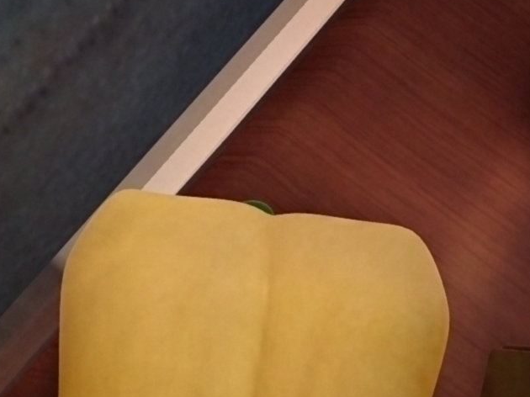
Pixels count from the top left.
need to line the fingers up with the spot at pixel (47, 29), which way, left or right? Left.
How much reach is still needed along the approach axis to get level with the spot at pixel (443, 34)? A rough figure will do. 6 cm.
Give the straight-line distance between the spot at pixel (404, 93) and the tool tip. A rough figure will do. 6 cm.
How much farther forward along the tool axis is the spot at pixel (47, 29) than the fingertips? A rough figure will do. 5 cm.
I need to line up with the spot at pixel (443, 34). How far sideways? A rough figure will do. 4 cm right.
